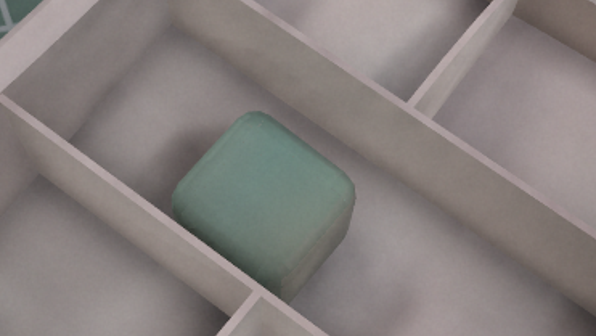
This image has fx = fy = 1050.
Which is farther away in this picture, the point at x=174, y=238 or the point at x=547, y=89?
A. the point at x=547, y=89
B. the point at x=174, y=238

A

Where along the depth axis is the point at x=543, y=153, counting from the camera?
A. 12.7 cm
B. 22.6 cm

B

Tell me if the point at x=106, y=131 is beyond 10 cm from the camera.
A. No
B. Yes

B

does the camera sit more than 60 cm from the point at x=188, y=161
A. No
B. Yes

A

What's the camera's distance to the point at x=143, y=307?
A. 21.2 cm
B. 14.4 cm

A

